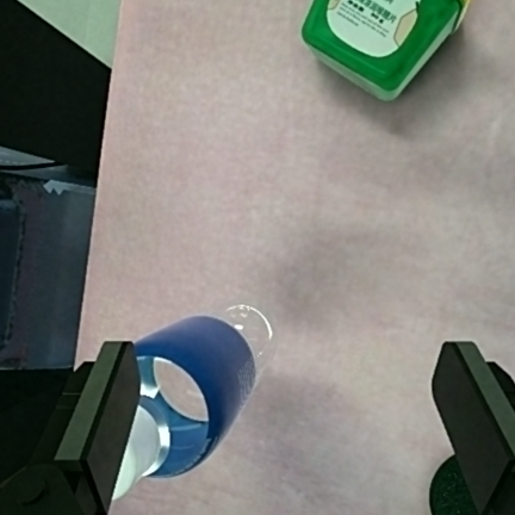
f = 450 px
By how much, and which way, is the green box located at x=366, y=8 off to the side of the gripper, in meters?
right by 0.06 m
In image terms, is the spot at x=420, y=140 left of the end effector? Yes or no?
no
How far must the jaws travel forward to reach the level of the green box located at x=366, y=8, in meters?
0.22 m
